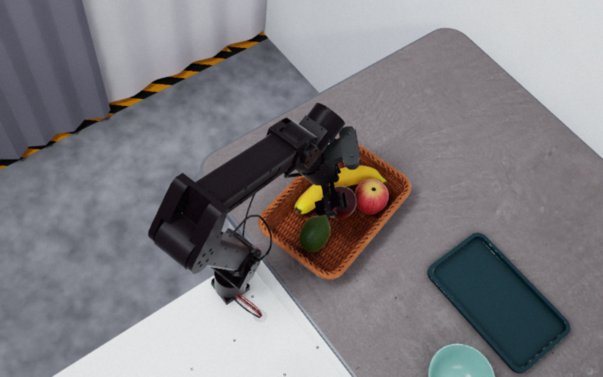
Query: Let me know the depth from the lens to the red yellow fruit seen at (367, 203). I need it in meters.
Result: 1.33
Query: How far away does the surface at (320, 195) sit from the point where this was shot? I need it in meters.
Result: 1.36
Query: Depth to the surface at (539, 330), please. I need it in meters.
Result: 1.29
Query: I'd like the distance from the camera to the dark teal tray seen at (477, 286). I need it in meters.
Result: 1.33
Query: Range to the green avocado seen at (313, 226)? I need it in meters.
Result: 1.29
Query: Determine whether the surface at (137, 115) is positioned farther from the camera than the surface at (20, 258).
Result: yes
